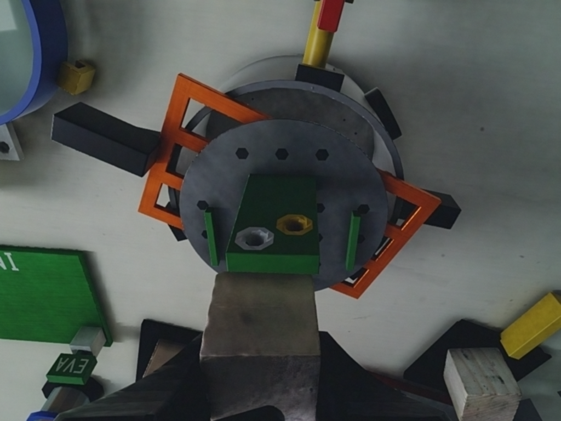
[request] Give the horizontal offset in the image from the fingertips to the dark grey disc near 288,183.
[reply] 0.010 m to the right to line up with the dark grey disc near 288,183.
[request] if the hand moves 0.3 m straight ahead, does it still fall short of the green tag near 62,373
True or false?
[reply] false
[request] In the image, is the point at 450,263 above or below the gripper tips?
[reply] The point at 450,263 appears above the gripper tips in the image.
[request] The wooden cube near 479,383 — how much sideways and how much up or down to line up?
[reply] The move is 0.196 m to the right and 0.135 m down.
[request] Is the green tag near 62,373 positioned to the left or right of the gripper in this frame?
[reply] Left!
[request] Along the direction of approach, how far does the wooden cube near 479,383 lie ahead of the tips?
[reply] About 0.167 m, forward only.
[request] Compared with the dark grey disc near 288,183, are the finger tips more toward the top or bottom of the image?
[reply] The finger tips are closer to the bottom edge than the dark grey disc near 288,183.
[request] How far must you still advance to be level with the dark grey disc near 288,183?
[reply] 0.041 m along the approach axis.
